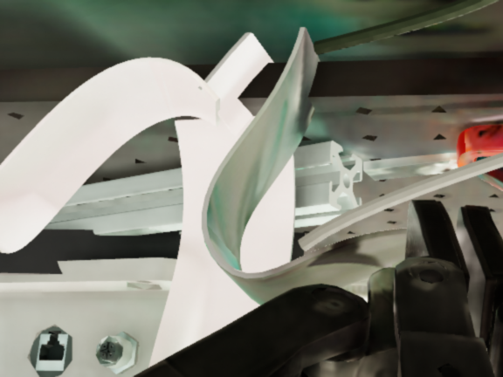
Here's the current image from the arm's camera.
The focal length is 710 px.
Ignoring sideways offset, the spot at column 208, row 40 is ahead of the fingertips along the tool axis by 0.07 metres.
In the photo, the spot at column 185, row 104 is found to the left of the gripper.
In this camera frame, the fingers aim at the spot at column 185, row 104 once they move up.
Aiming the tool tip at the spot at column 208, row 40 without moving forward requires 0.07 metres left and 0.04 metres up.
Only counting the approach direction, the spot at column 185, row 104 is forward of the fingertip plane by 0.08 metres.
